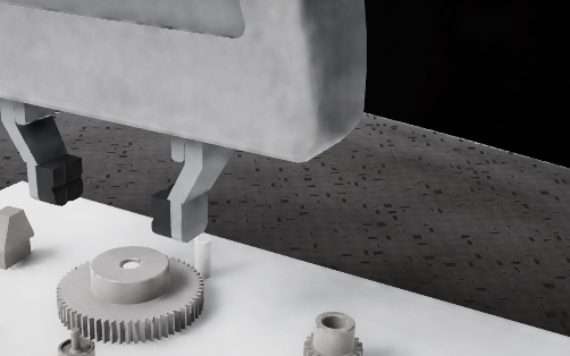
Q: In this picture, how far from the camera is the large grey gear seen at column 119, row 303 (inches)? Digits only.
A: 14.3
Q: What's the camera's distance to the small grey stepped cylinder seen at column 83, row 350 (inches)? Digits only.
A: 12.7
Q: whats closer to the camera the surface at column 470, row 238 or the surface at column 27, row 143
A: surface at column 27, row 143
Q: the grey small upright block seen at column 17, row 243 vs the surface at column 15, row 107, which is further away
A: grey small upright block seen at column 17, row 243
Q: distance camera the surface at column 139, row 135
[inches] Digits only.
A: 24.0
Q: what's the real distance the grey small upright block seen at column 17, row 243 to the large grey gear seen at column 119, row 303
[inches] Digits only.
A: 3.0
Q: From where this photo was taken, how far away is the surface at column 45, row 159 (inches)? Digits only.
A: 14.3
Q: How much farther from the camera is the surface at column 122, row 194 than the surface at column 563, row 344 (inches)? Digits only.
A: 5.8
